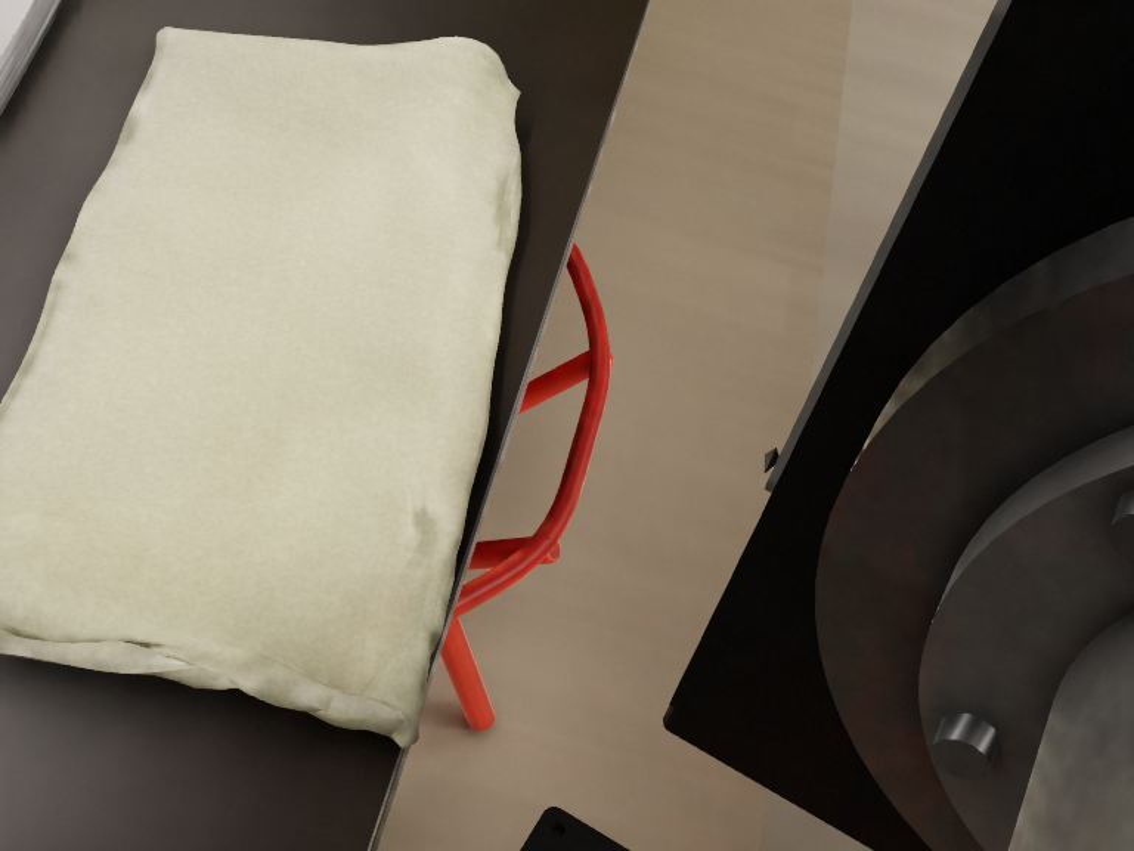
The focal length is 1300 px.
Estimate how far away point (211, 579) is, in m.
0.434
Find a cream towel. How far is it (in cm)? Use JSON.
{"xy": [306, 234], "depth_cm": 56.9}
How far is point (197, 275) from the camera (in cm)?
53.8
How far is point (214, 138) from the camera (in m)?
0.596
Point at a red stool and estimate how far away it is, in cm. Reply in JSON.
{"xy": [513, 556], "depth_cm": 73.9}
